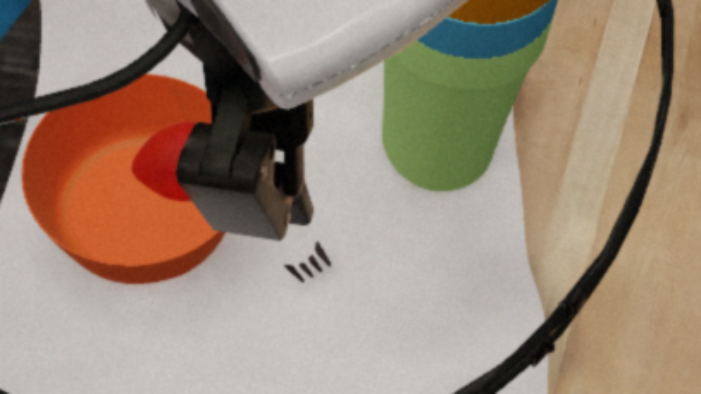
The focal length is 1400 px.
A string stretched from the orange cup seen at (484, 9) to the spot at pixel (16, 49) would measure 151.8 centimeters.
A string stretched from the spot at pixel (467, 248) to the spot at pixel (192, 50) would measure 36.9 centimeters.
A string stretched from the spot at pixel (448, 4) to the spot at pixel (195, 2) would measure 6.8 centimeters.
A string stretched from the spot at pixel (231, 202) to the spot at pixel (279, 47) would measure 11.6 centimeters.
The camera sees the orange cup seen at (484, 9) at a depth of 64.2 centimeters.
The spot at pixel (16, 49) has a depth from the camera of 205.4 centimeters.
